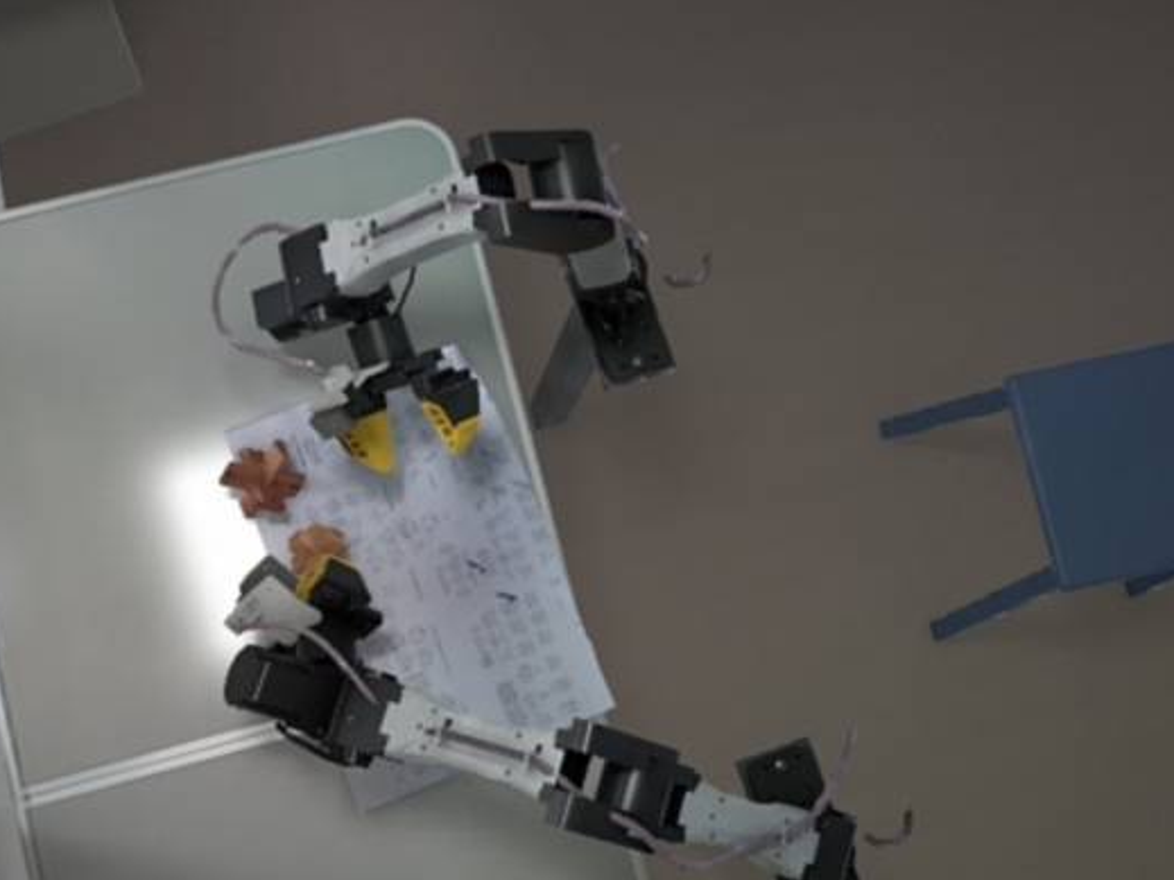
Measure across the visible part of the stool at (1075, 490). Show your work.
True size: about 28.0 cm
Edge pixels: (1044, 369), (1099, 585)
Size in pixels = sqrt((1099 - 1044)^2 + (585 - 369)^2) = 223 px
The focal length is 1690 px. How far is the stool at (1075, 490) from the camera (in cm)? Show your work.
Depth = focal length * true size / size in pixels = 1690 * 28.0 / 223 = 212.2 cm
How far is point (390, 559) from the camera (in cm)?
176.3
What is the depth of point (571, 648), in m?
1.757
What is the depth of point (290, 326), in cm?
161.4
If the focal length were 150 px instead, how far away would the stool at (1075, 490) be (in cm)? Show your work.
Depth = focal length * true size / size in pixels = 150 * 28.0 / 223 = 18.8 cm
